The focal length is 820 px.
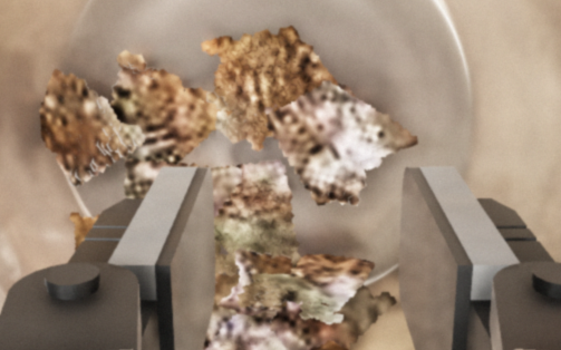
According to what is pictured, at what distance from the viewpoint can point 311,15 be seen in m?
0.148

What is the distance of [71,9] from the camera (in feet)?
0.479

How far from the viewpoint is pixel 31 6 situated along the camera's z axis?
0.138m

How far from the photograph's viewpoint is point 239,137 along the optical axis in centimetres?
15.0

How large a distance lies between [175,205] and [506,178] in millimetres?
71

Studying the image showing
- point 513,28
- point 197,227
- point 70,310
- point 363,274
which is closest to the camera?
point 70,310

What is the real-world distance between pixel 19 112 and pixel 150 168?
2.5 centimetres

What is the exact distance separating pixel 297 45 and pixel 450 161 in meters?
0.037

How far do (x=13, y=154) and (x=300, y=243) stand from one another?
0.057 m

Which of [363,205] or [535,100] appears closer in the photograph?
[535,100]

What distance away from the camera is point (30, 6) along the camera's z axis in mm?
138

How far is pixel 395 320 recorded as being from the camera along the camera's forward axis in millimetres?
157

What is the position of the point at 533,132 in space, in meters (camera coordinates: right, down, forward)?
(0.043, -0.007, 0.138)

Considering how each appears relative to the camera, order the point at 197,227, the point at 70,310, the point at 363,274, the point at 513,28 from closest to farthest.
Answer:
1. the point at 70,310
2. the point at 197,227
3. the point at 513,28
4. the point at 363,274

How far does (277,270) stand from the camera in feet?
0.510

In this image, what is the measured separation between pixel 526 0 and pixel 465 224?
0.048 metres

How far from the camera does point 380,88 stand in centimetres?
15.2

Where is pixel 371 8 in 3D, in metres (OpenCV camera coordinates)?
(0.017, -0.030, 0.147)

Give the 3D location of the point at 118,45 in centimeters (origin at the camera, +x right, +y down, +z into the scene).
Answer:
(-3.0, -2.4, 15.1)

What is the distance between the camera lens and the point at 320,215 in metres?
0.161

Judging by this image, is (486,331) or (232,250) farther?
(232,250)

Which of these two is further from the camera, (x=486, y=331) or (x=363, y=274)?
(x=363, y=274)

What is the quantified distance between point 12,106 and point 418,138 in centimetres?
7.5
